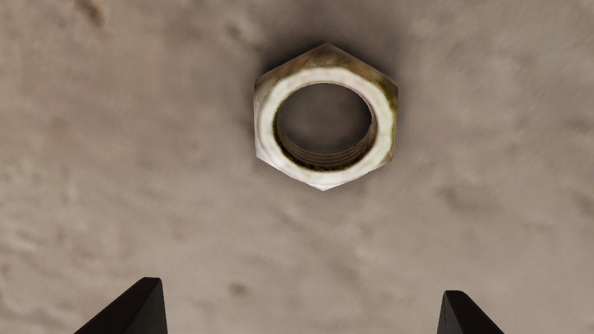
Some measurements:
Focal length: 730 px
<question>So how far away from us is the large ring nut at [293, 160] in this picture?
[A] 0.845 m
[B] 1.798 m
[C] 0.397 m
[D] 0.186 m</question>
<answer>D</answer>
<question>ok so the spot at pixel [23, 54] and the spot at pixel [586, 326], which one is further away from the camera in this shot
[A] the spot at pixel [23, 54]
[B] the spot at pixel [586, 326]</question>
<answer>B</answer>
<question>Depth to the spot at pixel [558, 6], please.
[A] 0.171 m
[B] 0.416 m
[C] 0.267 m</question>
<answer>A</answer>
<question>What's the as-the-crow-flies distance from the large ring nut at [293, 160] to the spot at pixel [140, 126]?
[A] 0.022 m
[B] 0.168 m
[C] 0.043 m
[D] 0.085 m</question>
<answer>C</answer>
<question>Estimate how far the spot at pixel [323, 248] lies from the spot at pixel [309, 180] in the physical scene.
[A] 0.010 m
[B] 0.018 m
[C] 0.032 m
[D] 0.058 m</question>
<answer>C</answer>
